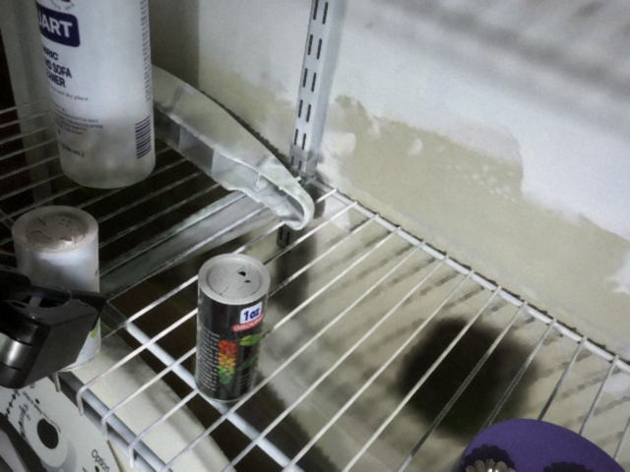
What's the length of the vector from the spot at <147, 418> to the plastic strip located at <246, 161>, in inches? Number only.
9.7
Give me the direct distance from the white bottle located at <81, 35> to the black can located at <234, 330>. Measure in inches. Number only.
9.9
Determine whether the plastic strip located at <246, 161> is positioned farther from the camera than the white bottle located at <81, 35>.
yes
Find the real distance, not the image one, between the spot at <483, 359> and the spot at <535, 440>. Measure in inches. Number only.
6.0
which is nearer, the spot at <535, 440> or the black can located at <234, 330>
spot at <535, 440>
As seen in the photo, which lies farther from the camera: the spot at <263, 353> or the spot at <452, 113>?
spot at <263, 353>
